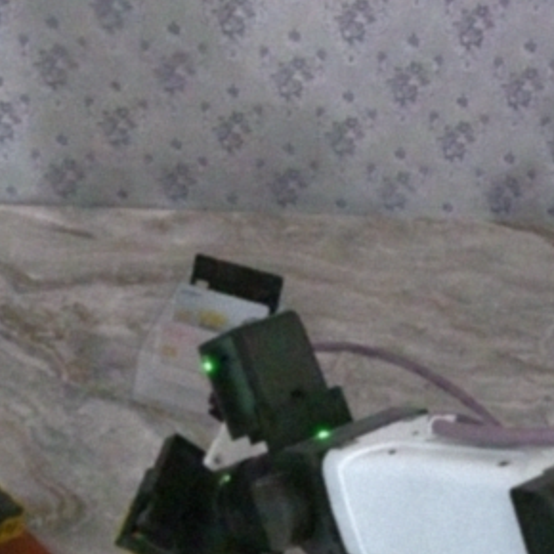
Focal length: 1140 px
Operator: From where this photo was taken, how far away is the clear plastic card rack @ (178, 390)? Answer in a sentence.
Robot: Relative to the camera, the clear plastic card rack @ (178, 390) sits at a depth of 0.967 m.
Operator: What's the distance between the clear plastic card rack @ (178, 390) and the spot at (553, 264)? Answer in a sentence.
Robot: The clear plastic card rack @ (178, 390) and the spot at (553, 264) are 0.429 m apart.
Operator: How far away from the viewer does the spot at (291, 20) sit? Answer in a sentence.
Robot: The depth of the spot at (291, 20) is 1.080 m.
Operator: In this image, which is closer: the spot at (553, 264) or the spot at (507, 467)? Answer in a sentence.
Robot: Of the spot at (553, 264) and the spot at (507, 467), the shallower in depth is the spot at (507, 467).
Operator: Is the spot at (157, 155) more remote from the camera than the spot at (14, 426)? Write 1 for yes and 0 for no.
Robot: 1
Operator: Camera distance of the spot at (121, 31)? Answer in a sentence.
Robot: The camera is separated from the spot at (121, 31) by 1.091 m.
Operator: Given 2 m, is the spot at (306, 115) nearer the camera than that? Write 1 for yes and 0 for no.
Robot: 1
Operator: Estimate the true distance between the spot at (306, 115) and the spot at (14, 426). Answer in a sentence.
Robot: The direct distance between the spot at (306, 115) and the spot at (14, 426) works out to 0.421 m.
